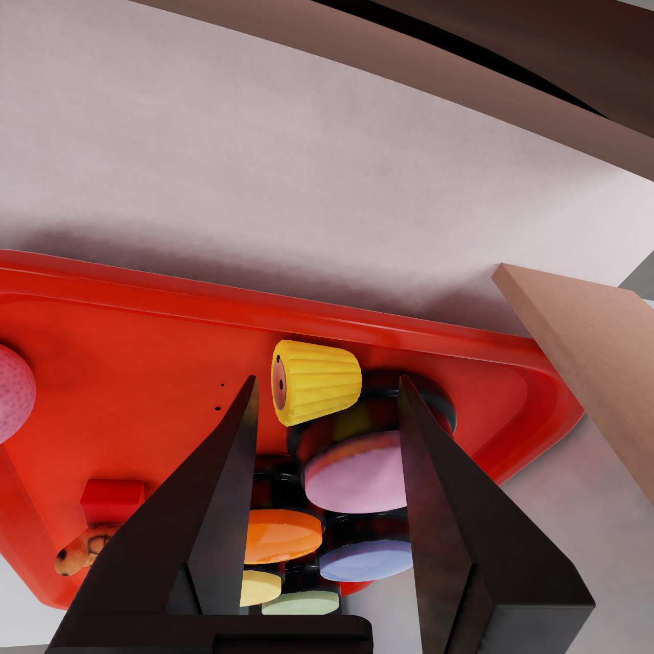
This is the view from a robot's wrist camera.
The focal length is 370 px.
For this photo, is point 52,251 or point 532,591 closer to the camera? point 532,591
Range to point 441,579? 3.9 in
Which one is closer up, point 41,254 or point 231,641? point 231,641
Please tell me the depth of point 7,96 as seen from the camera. 4.2 in
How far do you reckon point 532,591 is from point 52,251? 7.0 in
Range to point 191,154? 4.7 in
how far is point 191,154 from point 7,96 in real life 2.0 in
